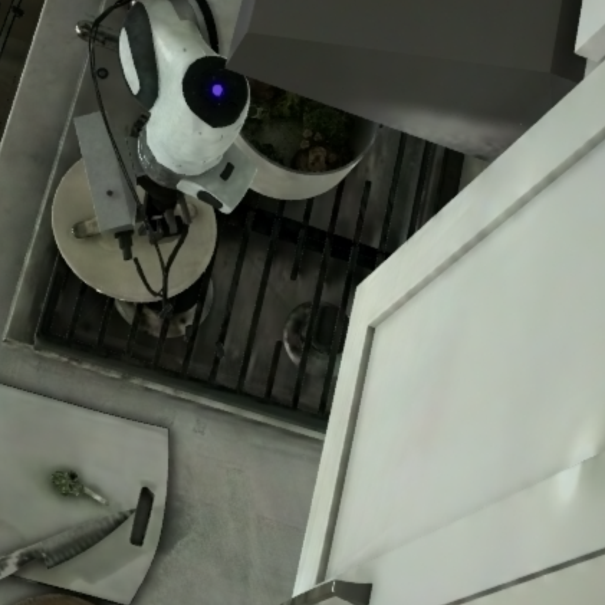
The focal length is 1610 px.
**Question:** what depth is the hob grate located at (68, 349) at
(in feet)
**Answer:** 6.2 ft

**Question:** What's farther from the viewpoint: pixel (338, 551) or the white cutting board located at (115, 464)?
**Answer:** the white cutting board located at (115, 464)

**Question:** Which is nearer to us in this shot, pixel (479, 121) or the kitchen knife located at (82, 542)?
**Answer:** pixel (479, 121)

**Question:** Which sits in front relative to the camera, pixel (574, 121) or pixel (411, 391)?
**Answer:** pixel (574, 121)

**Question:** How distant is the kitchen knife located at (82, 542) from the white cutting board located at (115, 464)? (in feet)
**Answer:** 0.3 ft

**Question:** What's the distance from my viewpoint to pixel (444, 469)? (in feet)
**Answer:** 3.7 ft

